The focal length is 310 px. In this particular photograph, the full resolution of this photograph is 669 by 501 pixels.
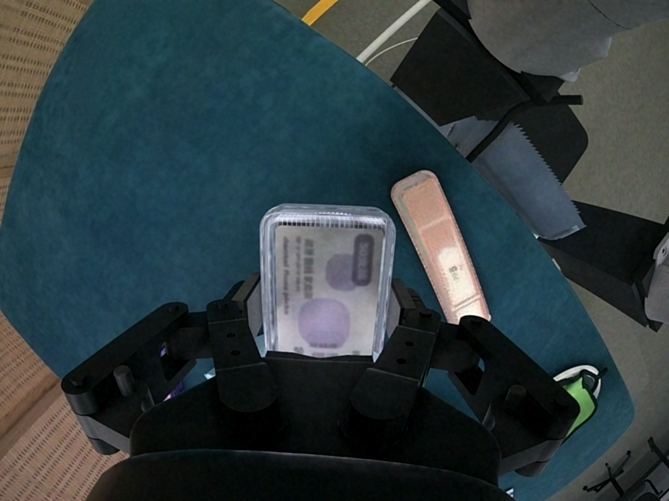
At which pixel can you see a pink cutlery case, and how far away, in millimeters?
(438,221), 293 millimeters

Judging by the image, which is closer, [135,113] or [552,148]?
[135,113]

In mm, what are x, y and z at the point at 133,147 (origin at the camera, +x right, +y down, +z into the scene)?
(-231, -118, 292)

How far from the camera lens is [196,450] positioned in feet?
0.087

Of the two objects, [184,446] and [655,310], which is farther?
[655,310]

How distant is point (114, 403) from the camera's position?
0.061m

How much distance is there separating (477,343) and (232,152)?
286mm

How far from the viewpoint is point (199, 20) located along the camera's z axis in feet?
0.831

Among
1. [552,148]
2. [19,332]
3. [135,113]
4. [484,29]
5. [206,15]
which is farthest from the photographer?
[552,148]

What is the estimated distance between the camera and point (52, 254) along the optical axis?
1.073 ft

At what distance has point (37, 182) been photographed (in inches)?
11.72

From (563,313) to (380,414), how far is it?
434 millimetres

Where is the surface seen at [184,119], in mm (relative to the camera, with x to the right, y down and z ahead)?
(-160, -140, 285)

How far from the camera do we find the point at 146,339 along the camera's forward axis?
8.1 cm

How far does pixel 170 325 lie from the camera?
3.62 inches

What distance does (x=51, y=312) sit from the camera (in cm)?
35.5

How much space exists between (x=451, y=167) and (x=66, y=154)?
478 mm

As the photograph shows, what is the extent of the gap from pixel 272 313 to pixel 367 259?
5.1cm
